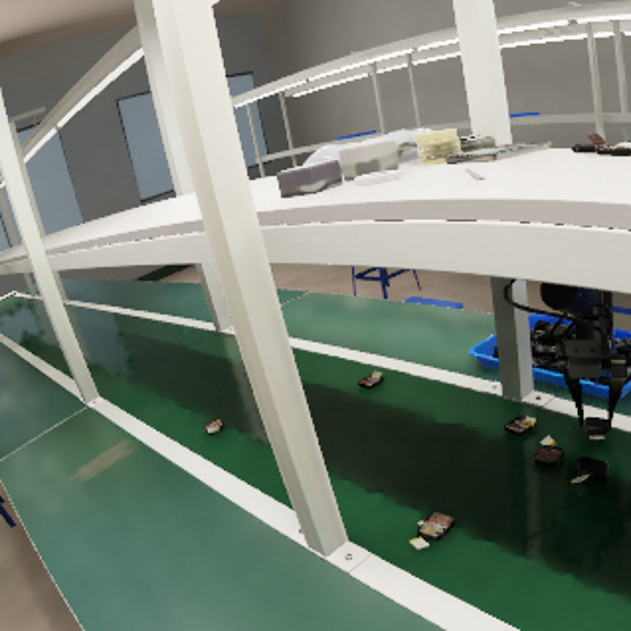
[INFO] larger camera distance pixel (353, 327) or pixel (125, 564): Pixel (353, 327)
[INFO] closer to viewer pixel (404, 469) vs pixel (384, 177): Pixel (384, 177)
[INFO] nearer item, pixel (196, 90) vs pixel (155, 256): Pixel (196, 90)
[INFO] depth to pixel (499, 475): 73.6 cm
